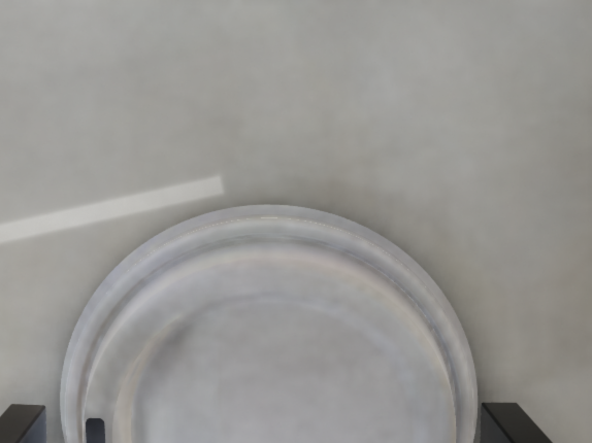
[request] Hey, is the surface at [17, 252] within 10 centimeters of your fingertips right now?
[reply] Yep
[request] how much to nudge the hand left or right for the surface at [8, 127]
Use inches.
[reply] 2.1 inches to the left.
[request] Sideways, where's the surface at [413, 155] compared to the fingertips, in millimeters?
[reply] Just about 31 millimeters to the right.
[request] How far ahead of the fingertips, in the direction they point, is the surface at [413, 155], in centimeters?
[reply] 0.6 centimeters.
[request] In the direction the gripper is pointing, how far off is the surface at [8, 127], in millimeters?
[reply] 6 millimeters along the approach axis.
